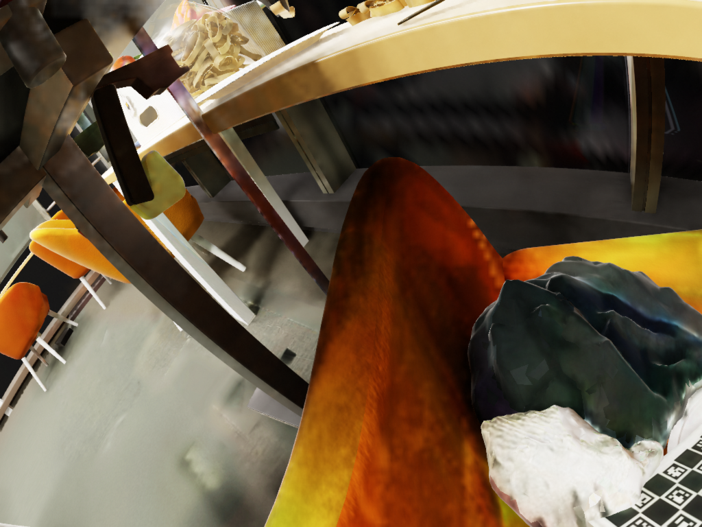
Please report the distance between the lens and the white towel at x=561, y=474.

5.6 inches

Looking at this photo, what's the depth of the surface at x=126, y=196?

10.4 inches

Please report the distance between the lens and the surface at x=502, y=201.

31.9 inches

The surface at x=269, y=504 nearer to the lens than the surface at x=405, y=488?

no

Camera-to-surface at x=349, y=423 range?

5.4 inches

